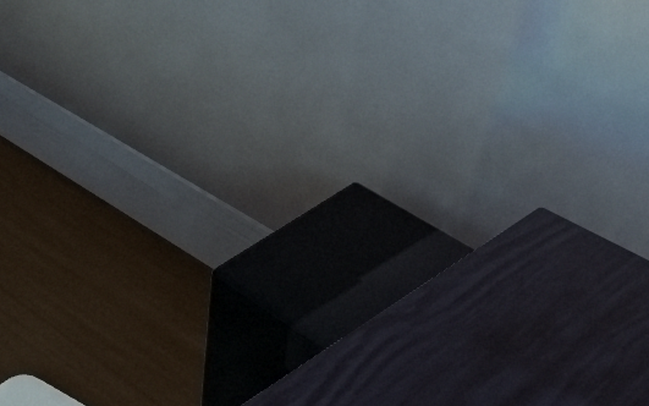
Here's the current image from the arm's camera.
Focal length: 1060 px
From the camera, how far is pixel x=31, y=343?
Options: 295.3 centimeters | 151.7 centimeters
151.7 centimeters
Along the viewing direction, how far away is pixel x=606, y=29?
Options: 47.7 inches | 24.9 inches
47.7 inches
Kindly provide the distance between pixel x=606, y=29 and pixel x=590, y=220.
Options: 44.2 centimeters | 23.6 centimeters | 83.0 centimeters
23.6 centimeters
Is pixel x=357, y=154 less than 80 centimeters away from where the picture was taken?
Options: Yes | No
No
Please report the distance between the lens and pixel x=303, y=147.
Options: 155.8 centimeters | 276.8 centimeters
155.8 centimeters
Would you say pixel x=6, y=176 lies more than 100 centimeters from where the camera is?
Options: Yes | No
Yes
